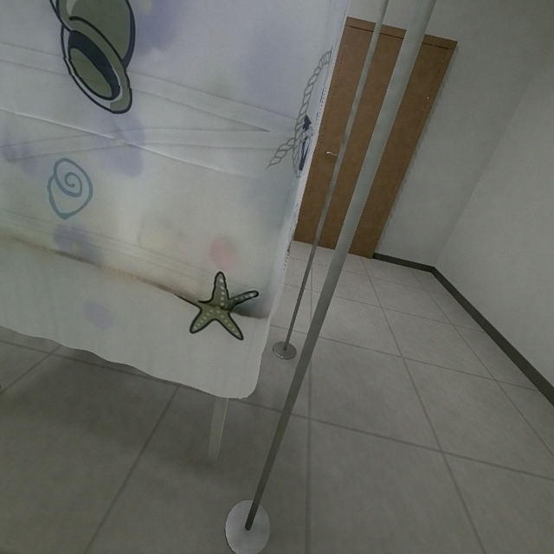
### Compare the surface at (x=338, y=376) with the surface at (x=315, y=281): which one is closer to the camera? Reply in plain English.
Looks like the surface at (x=338, y=376).

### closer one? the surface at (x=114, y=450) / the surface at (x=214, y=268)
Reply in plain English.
The surface at (x=214, y=268).

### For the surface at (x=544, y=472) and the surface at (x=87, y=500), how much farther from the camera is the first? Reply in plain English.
16.0 inches more distance.

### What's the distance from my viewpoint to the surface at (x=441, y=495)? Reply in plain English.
41.1 inches, roughly.

